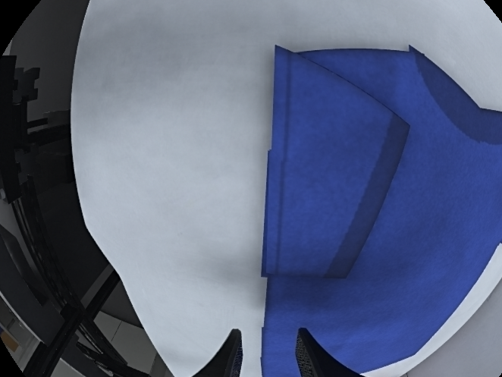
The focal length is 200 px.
Question: How far away is the spot at pixel column 317, row 282 from the hand's fingertips (metres)? Format: JSON
Answer: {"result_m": 0.052}

Question: Hey, is the spot at pixel column 361, row 364 within 0.1 m of your fingertips right now? Format: JSON
Answer: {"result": false}

Question: Need to align with the spot at pixel column 362, row 304: what's my horizontal and vertical correction (metres)? Format: JSON Positive means left and up.
Answer: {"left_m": -0.078, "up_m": 0.006}

Question: If the hand keeps moving straight where it points, how far until the fingertips are level with the spot at pixel column 362, row 304 (metres)? Format: JSON
Answer: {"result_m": 0.026}

